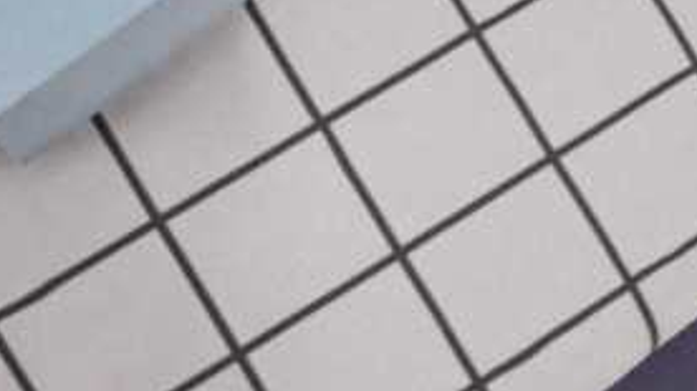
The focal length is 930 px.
how far apart the spot at pixel (99, 303) and the spot at pixel (6, 364)
(Unit: mm) Answer in JSON.

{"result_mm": 26}

Please report the distance between the lens and the spot at pixel (584, 195). (Unit: mm) Answer in JSON.

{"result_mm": 250}

Which sits further from the lens, the spot at pixel (604, 230) or the spot at pixel (6, 364)? Answer in JSON.

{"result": "spot at pixel (604, 230)"}

How far is the spot at pixel (501, 225) to the spot at pixel (476, 303) (mm)? Answer in JSON.

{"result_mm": 21}

